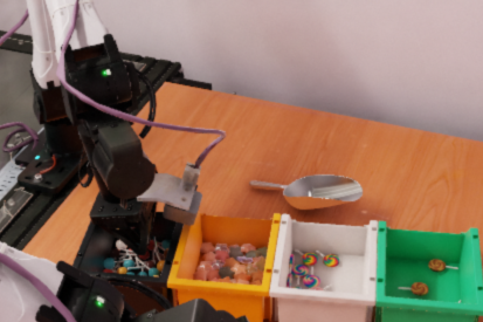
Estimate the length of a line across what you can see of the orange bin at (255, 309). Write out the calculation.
True span ≈ 12.0 cm
Opposite edges: (173, 262), (272, 271)
Apparent span = √((272 − 173)² + (271 − 262)²) = 99 px
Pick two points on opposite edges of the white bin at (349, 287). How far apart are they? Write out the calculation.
True span ≈ 12.1 cm
Opposite edges: (272, 273), (376, 280)
Apparent span = √((376 − 272)² + (280 − 273)²) = 104 px
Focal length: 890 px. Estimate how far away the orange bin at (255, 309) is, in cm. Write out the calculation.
Depth = focal length × true span / apparent span = 890 × 12.0 / 99 = 107.9 cm
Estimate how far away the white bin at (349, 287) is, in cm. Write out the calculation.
Depth = focal length × true span / apparent span = 890 × 12.1 / 104 = 103.5 cm
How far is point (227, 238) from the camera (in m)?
1.19
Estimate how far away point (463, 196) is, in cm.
126.5
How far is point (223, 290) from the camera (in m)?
1.04
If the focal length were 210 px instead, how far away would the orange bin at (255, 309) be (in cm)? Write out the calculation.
Depth = focal length × true span / apparent span = 210 × 12.0 / 99 = 25.5 cm
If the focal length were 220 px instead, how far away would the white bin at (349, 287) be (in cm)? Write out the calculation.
Depth = focal length × true span / apparent span = 220 × 12.1 / 104 = 25.6 cm
